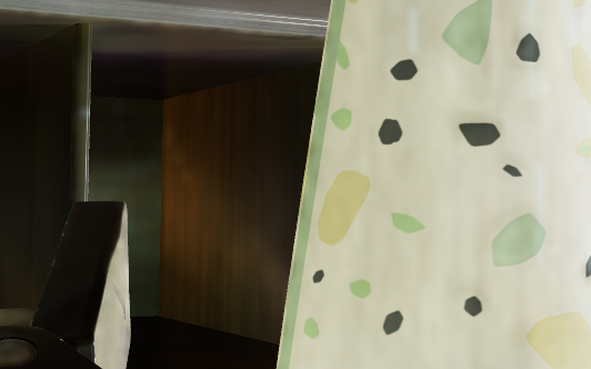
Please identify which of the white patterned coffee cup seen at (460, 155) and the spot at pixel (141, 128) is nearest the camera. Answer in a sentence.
Of the white patterned coffee cup seen at (460, 155) and the spot at pixel (141, 128), the one in front from the camera's view is the white patterned coffee cup seen at (460, 155).
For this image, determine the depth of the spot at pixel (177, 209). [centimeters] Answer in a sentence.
The depth of the spot at pixel (177, 209) is 65.1 cm.
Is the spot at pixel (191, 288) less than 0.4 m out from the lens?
nope
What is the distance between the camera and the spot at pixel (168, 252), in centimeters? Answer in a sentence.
In this image, the depth of the spot at pixel (168, 252) is roughly 66.1 cm.
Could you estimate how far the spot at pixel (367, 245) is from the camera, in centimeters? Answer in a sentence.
The camera is separated from the spot at pixel (367, 245) by 24.9 cm.
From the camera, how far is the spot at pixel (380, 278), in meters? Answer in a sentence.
The distance between the lens and the spot at pixel (380, 278) is 0.246 m.
